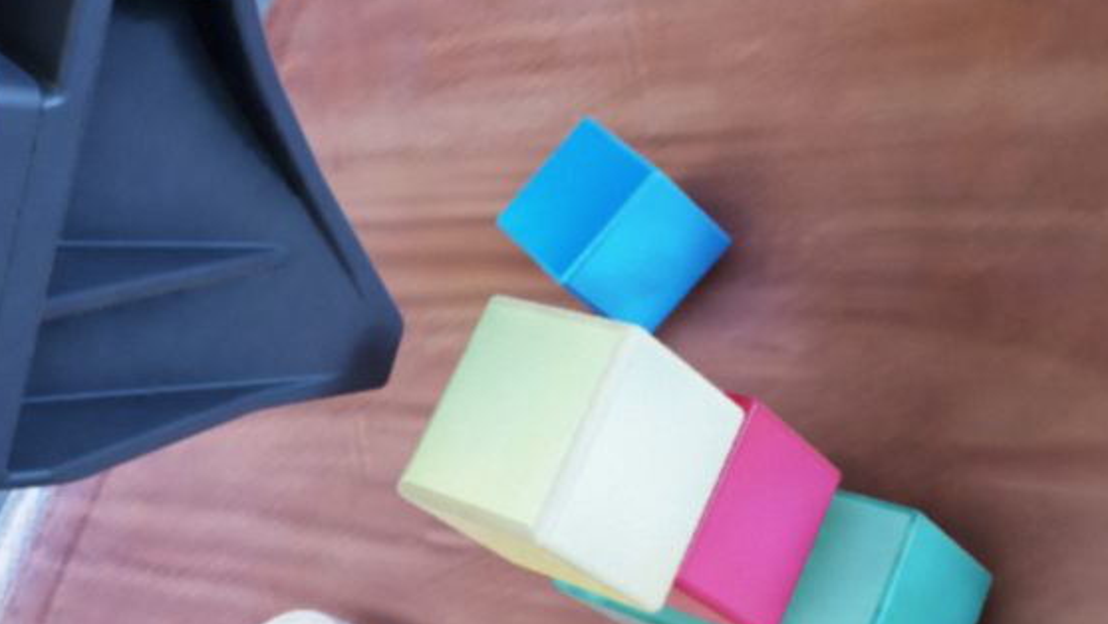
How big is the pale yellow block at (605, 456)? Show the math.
Physical span ~ 3.9 cm
Endpoints: (445, 387), (706, 501)
Apparent span = sqrt((706 - 445)**2 + (501 - 387)**2) = 285 px
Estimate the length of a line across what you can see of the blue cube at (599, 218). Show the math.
Physical span ~ 4.0 cm
Endpoints: (540, 167), (686, 294)
Apparent span = sqrt((686 - 540)**2 + (294 - 167)**2) = 194 px
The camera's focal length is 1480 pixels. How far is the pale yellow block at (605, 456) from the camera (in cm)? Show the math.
Depth = focal length * physical span / apparent span = 1480 * 3.9 / 285 = 20.3 cm
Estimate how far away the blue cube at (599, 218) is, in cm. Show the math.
Depth = focal length * physical span / apparent span = 1480 * 4.0 / 194 = 30.5 cm
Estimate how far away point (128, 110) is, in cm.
17.9
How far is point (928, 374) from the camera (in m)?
0.266
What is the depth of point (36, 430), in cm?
18.1
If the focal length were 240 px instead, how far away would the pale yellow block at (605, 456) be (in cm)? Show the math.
Depth = focal length * physical span / apparent span = 240 * 3.9 / 285 = 3.3 cm
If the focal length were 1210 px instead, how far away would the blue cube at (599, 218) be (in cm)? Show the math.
Depth = focal length * physical span / apparent span = 1210 * 4.0 / 194 = 24.9 cm
